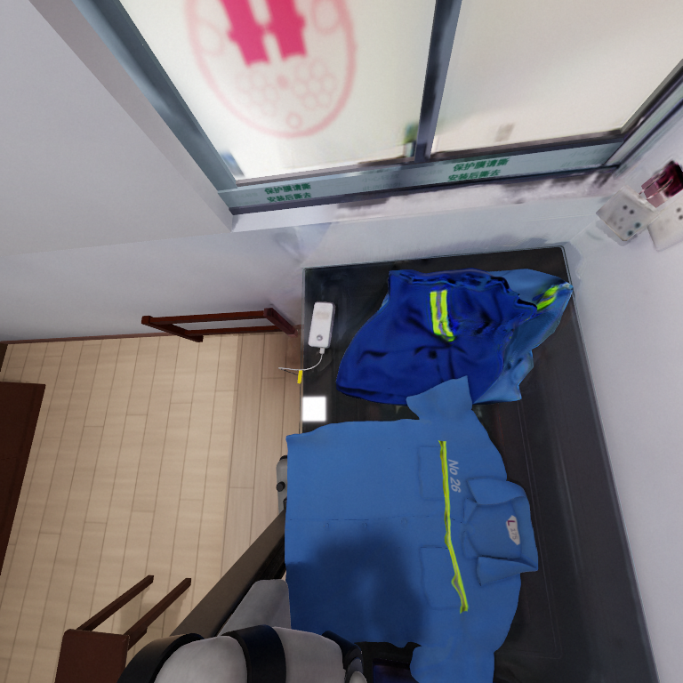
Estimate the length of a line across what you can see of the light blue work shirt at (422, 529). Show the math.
Physical size ≈ 68.0 cm
Edge pixels: (284, 529), (533, 529)
Size in the image = 533 - 284 = 249 px
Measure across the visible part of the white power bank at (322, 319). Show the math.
Physical size ≈ 15.9 cm
Edge pixels: (318, 347), (325, 301)
Size in the image = √((325 - 318)² + (347 - 301)²) = 47 px
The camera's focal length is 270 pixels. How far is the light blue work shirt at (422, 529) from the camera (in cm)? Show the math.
Depth = focal length × physical size / size in the image = 270 × 68.0 / 249 = 73.7 cm
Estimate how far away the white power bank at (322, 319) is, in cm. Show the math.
Depth = focal length × physical size / size in the image = 270 × 15.9 / 47 = 91.3 cm
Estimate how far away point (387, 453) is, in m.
0.80
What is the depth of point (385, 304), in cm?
89.0
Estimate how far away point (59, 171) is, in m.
0.57
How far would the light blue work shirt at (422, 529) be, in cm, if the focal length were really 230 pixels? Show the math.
Depth = focal length × physical size / size in the image = 230 × 68.0 / 249 = 62.8 cm
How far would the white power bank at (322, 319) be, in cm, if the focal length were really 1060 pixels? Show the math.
Depth = focal length × physical size / size in the image = 1060 × 15.9 / 47 = 358.6 cm
